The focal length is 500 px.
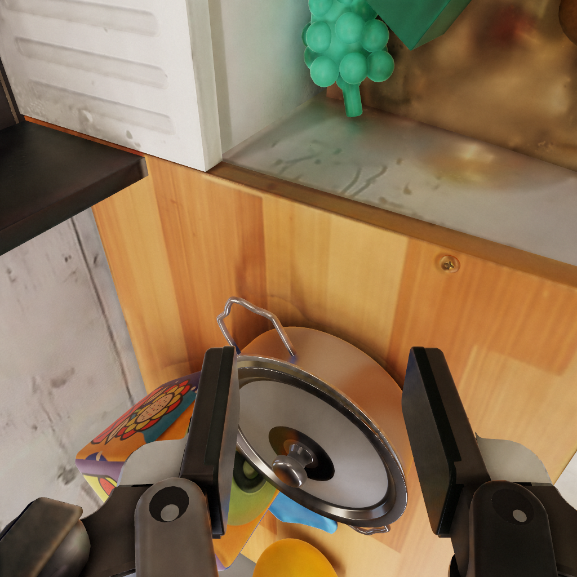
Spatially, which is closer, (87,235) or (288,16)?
(288,16)

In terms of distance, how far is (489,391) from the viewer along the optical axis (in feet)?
0.627

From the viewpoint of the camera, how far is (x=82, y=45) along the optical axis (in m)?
0.200

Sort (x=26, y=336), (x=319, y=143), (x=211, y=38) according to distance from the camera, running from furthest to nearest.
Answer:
(x=26, y=336) > (x=319, y=143) > (x=211, y=38)

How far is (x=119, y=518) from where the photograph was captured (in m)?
0.086

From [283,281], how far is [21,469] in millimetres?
200

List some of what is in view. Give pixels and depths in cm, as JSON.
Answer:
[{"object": "green toy", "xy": [350, 36], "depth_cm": 21.5}]

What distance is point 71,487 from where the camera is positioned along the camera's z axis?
0.335 metres

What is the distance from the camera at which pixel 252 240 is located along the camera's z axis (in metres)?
0.213

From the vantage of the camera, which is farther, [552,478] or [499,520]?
[552,478]

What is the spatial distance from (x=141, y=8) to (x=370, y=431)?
6.83 inches

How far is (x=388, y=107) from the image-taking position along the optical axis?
10.01 inches

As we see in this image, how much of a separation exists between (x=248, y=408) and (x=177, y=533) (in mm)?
153

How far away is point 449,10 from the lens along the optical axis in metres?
0.194

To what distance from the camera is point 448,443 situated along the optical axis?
0.096 m

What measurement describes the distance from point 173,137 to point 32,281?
111 millimetres

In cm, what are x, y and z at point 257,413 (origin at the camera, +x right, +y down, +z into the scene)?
(-1.4, 5.7, 22.6)

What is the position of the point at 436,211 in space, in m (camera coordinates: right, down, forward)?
(0.055, -0.029, 0.185)
